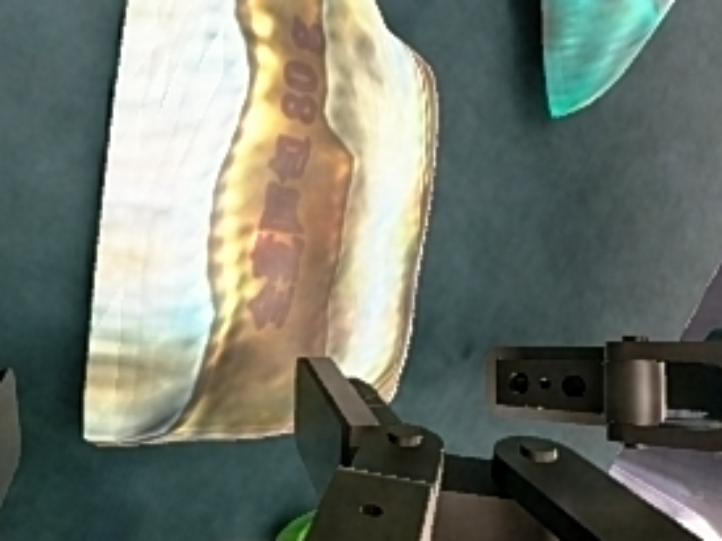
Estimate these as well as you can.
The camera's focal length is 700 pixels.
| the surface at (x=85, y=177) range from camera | 17 centimetres |
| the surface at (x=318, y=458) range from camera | 13 centimetres |
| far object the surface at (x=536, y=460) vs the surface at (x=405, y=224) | the surface at (x=405, y=224) |
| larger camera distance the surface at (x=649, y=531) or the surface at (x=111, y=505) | the surface at (x=111, y=505) |
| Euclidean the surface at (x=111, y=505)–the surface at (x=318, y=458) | 9 centimetres |
